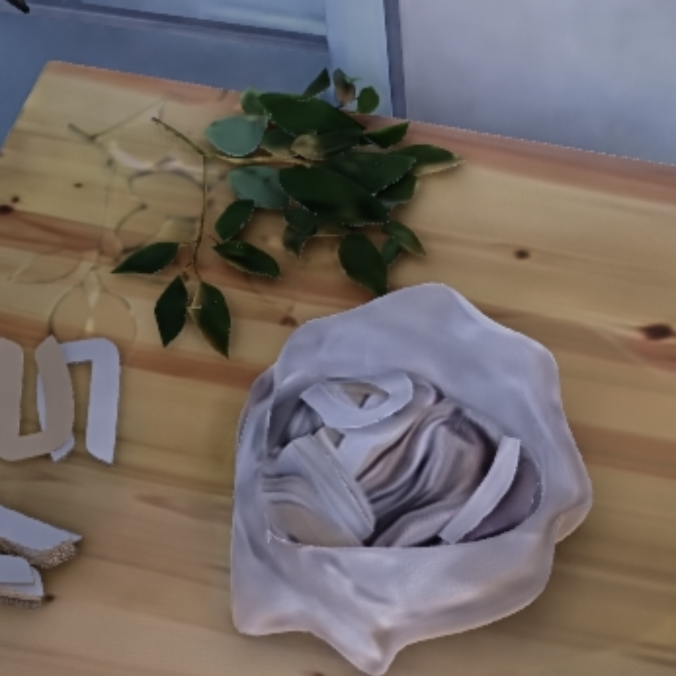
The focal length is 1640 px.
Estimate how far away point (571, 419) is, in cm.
132.9
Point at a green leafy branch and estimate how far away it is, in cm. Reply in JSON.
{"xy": [331, 210], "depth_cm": 141.0}
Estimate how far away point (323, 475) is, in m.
1.22
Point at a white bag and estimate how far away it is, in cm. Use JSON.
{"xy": [489, 366], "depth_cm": 123.1}
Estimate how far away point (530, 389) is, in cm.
122.7
